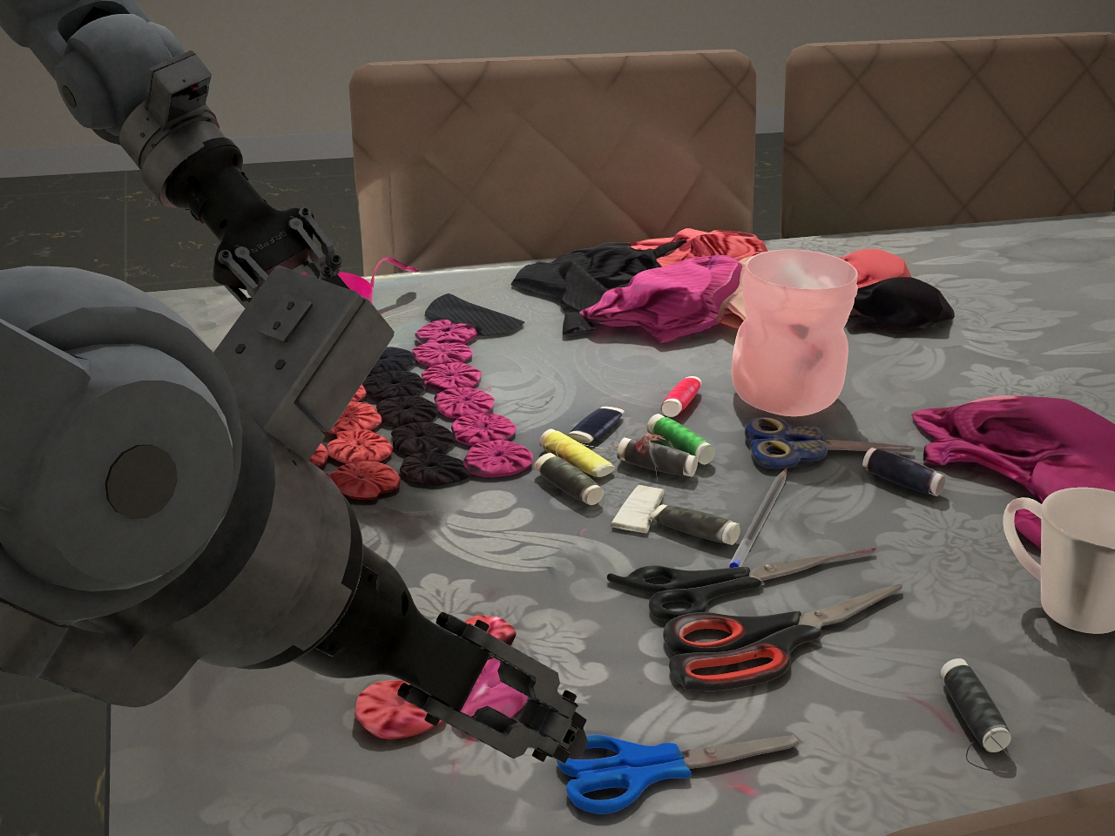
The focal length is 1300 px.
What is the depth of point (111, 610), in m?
0.346
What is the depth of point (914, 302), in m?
1.198
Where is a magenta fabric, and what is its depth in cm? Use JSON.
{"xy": [672, 313], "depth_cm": 118.4}
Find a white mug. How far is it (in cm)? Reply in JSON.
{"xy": [1089, 607], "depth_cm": 78.5}
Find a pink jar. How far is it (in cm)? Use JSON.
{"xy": [788, 334], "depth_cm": 100.9}
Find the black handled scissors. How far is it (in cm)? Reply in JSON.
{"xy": [691, 583], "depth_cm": 82.5}
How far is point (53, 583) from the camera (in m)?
0.327
